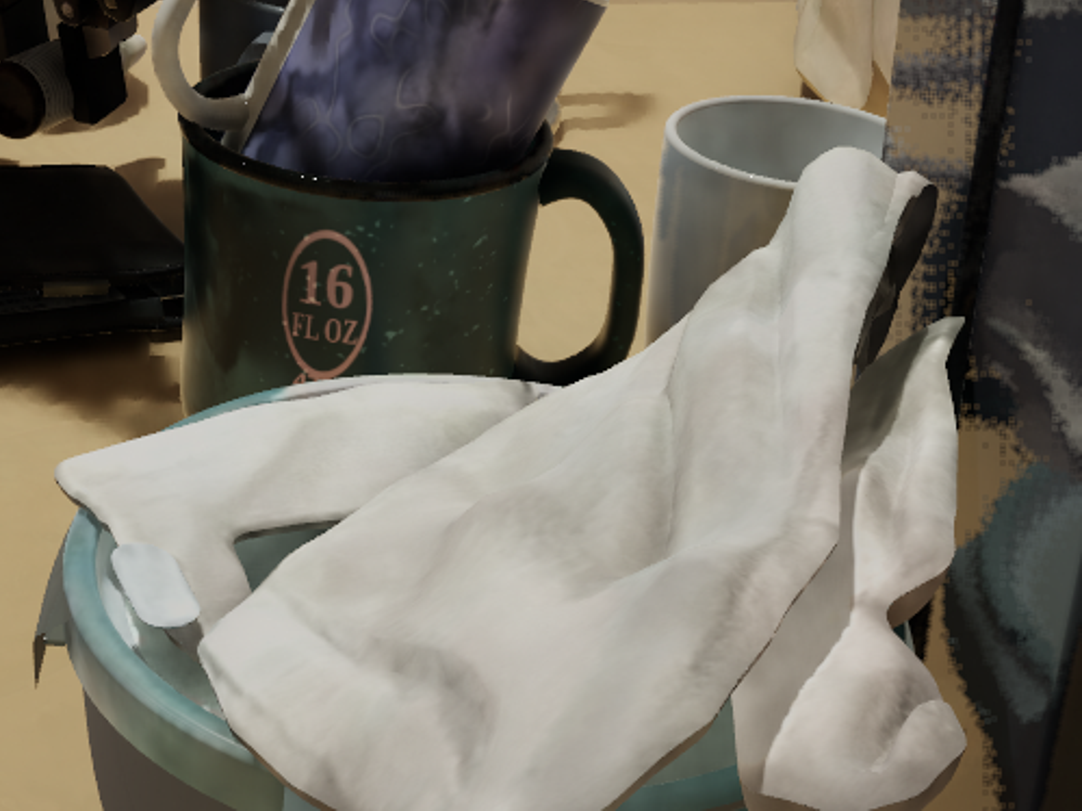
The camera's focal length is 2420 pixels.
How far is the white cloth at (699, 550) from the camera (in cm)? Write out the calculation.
Actual span ≈ 13.2 cm
Endpoints: (236, 739), (957, 446)
Span in the image = √((957 - 236)² + (739 - 446)²) = 778 px
Distance from the camera = focal length × actual span / span in the image = 2420 × 13.2 / 778 = 41.1 cm
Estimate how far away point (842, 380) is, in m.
0.41
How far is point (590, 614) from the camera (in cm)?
37.0
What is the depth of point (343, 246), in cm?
62.4
